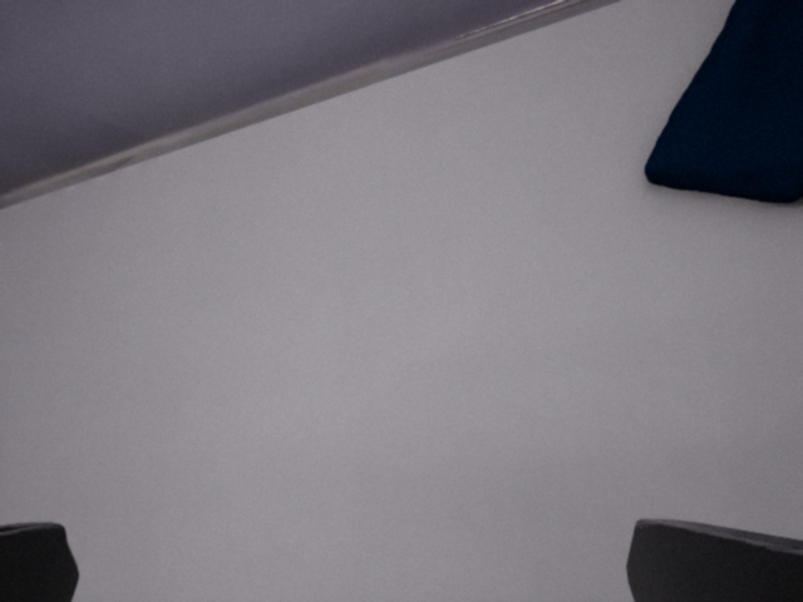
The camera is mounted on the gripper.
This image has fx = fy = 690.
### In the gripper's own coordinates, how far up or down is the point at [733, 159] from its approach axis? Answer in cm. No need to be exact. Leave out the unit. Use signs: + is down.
3

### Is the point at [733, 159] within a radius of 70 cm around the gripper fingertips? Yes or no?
Yes

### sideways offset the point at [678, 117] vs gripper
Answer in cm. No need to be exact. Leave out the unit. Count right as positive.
17

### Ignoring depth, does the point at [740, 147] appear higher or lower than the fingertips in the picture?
Higher

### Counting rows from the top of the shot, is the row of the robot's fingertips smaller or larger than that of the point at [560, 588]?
Smaller

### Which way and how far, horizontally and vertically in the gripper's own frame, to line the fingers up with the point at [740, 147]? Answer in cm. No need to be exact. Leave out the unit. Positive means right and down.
(19, 3)

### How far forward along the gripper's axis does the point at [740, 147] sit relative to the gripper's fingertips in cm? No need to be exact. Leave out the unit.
28

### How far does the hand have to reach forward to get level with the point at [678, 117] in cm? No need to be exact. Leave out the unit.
32

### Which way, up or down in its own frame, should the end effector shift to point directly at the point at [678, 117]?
down

